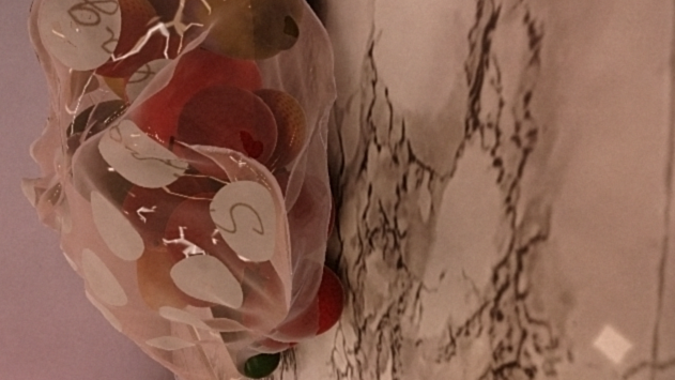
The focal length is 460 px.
1. Depth to the clear plastic container at (185, 285), please. Reply in plain English.
The clear plastic container at (185, 285) is at a depth of 7.0 inches.
2. Depth to point (46, 4), please. Reply in plain English.
Point (46, 4) is at a depth of 6.2 inches.
3. Depth to point (643, 193), please. Reply in plain English.
Point (643, 193) is at a depth of 3.6 inches.
4. Depth to point (186, 164), please. Reply in plain English.
Point (186, 164) is at a depth of 5.9 inches.
5. Depth to point (339, 179), please. Reply in plain English.
Point (339, 179) is at a depth of 7.7 inches.
